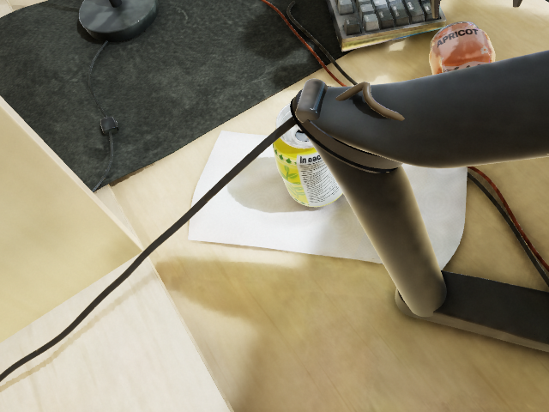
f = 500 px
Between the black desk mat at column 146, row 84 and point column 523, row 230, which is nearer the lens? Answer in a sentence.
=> Of point column 523, row 230 and the black desk mat at column 146, row 84, the one in front from the camera's view is point column 523, row 230.
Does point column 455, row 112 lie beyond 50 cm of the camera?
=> No
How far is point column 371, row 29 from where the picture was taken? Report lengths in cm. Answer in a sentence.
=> From the viewpoint of this photo, point column 371, row 29 is 62.6 cm away.
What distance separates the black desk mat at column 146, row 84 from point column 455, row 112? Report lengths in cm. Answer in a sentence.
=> The 3D distance between the black desk mat at column 146, row 84 and point column 455, row 112 comes to 53.8 cm.
